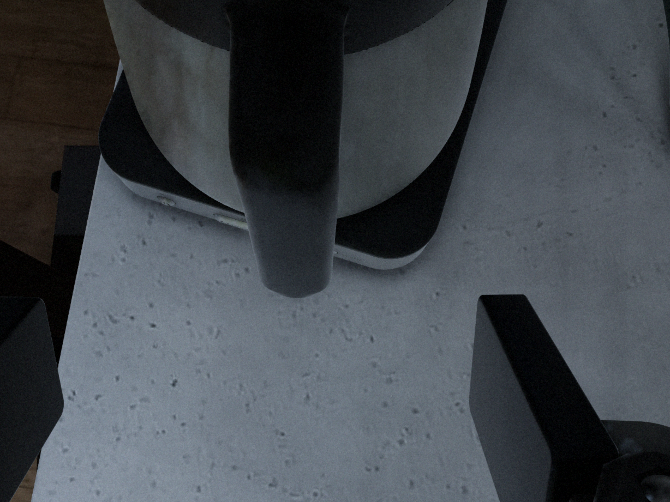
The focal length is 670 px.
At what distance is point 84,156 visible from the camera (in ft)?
3.949

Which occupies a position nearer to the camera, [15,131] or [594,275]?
[594,275]

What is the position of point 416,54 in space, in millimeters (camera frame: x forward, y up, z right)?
(202, 59, 24)

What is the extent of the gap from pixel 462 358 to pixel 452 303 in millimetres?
29

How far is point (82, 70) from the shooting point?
1367 mm

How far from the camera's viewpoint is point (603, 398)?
0.342m

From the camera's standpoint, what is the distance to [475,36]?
9.31 inches

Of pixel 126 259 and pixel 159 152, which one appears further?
pixel 126 259

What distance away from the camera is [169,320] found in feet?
1.132

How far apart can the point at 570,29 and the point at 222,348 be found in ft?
0.872

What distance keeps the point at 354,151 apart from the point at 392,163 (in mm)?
28

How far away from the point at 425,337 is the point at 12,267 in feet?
2.229

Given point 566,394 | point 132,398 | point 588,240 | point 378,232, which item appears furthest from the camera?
point 588,240

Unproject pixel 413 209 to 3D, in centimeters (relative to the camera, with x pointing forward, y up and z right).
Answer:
(31.9, 2.0, 3.7)

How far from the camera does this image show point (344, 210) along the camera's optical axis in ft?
0.947

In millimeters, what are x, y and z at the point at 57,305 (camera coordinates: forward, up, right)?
(1003, -82, -417)

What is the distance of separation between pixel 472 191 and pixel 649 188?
0.319 ft

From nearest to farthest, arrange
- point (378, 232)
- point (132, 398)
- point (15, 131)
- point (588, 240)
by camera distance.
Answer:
1. point (378, 232)
2. point (132, 398)
3. point (588, 240)
4. point (15, 131)

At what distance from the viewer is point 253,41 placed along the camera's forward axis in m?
0.155

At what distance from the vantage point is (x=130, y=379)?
33.8cm

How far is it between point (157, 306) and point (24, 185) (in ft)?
3.633

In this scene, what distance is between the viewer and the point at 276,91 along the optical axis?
152mm

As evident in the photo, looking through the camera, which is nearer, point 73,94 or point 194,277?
point 194,277
